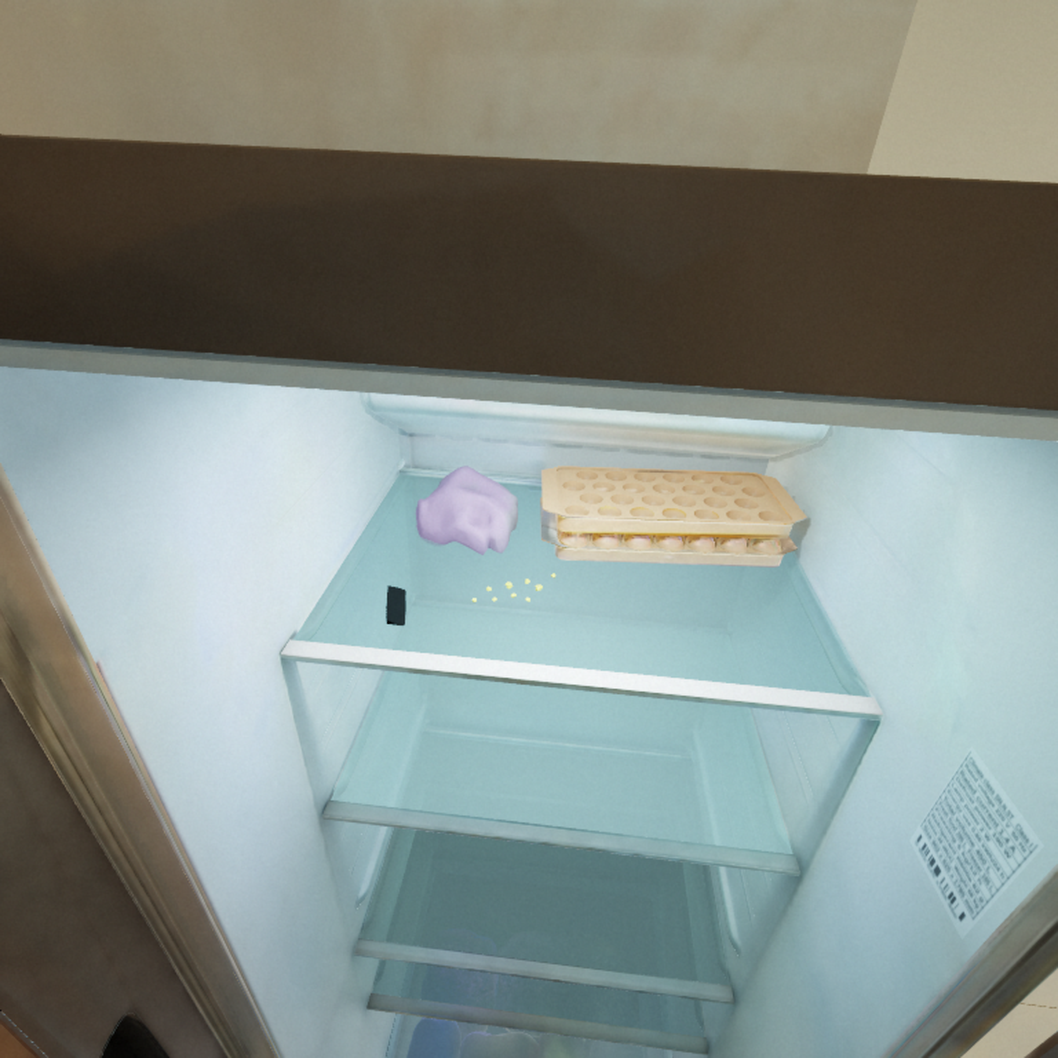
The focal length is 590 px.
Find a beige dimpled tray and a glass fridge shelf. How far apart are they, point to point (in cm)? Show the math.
Beige dimpled tray: at (675, 498), depth: about 59.3 cm
Glass fridge shelf: at (609, 612), depth: about 50.8 cm
Offset in the image plane: about 13.0 cm
Depth offset = 59.3 - 50.8 = 8.5 cm
Straight-line distance = sqrt(offset in the image plane^2 + depth offset^2) = sqrt(13.0^2 + 8.5^2) = 15.5 cm
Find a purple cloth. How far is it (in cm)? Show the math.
Pixel: (449, 511)
Opposite edges: (425, 497), (517, 521)
Span in pixels = sqrt((517 - 425)^2 + (521 - 497)^2) = 95 px
Real span: about 9.4 cm
Depth = focal length * real span / span in pixels = 590 * 9.4 / 95 = 58.4 cm
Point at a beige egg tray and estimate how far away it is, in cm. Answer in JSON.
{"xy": [548, 528], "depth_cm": 59.1}
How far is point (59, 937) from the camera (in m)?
0.298
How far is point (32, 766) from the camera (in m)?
0.273
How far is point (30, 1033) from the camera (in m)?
0.286
